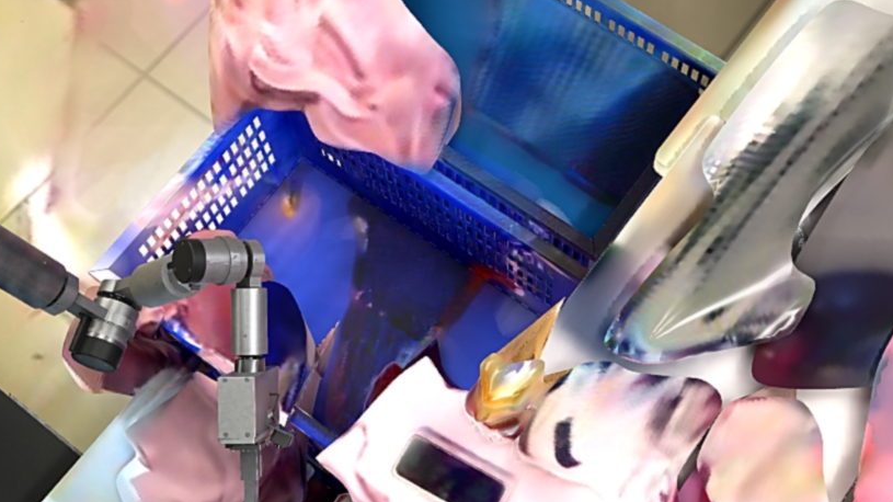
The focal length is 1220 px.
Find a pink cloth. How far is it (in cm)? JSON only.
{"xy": [395, 80], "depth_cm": 199.0}
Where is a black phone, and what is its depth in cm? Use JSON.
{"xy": [476, 494], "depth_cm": 163.4}
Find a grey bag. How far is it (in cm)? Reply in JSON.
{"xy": [751, 231], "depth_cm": 172.5}
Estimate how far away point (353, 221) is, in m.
2.293
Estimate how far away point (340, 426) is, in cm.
214.5
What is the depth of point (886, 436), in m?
1.615
